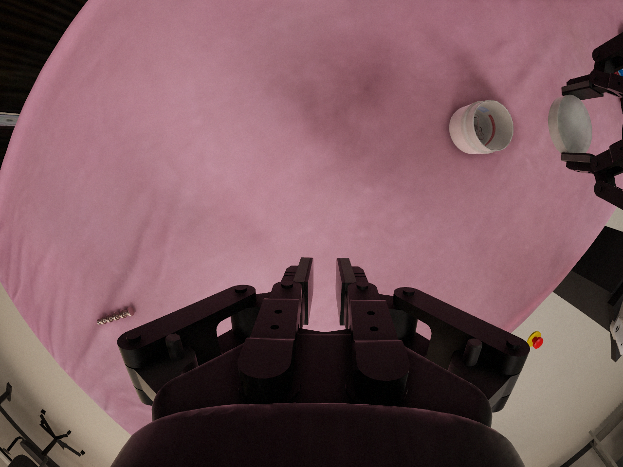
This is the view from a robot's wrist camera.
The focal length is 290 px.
Prompt: how far is pixel (161, 116) from the white jar at (489, 110) in real life
(in millimetres) Reply in plain English.
Response: approx 327mm

Prompt: Which has the larger distance to the camera, pixel (101, 322) or the white jar at (489, 110)? Reply in plain English.
Response: The more distant is pixel (101, 322).

Prompt: Need to know the nearer one: pixel (597, 197) or pixel (117, 3). Reply in plain English.
Response: Pixel (117, 3) is nearer.

